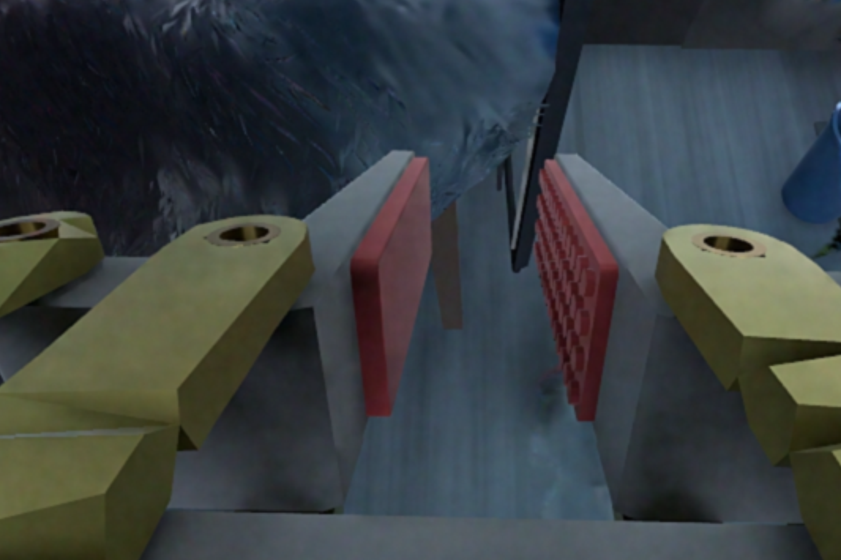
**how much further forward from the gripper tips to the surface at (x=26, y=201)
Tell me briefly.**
The surface at (x=26, y=201): 15.5 cm.

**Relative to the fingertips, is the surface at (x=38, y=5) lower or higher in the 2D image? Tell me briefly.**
In the 2D image, the surface at (x=38, y=5) appears higher than the fingertips.

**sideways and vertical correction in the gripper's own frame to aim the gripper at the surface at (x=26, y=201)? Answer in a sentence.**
Shift 24.1 cm left and 4.2 cm down.

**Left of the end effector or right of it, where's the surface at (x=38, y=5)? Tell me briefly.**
Going by the photo, left.

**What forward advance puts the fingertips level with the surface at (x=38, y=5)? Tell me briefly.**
Roughly 15.0 cm ahead of the tips.

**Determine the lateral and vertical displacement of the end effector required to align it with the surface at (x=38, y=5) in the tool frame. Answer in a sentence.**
Move the gripper 19.3 cm left and 4.5 cm up.

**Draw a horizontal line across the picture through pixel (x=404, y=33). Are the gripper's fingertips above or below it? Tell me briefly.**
In the picture, the gripper's fingertips are below pixel (x=404, y=33).

